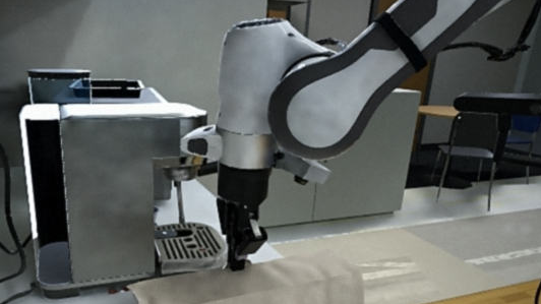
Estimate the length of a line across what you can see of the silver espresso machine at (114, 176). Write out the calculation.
Actual span: about 30.2 cm
Edges: (113, 103), (117, 284)
Span in pixels = sqrt((117 - 113)^2 + (284 - 103)^2) = 181 px
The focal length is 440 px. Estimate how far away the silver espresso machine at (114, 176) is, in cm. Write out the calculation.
Distance = focal length * actual span / span in pixels = 440 * 30.2 / 181 = 73.4 cm
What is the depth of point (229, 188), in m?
0.59
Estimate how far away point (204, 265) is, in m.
0.79
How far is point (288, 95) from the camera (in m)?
0.44
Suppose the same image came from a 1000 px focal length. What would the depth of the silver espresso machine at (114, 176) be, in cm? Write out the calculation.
Distance = focal length * actual span / span in pixels = 1000 * 30.2 / 181 = 166.9 cm
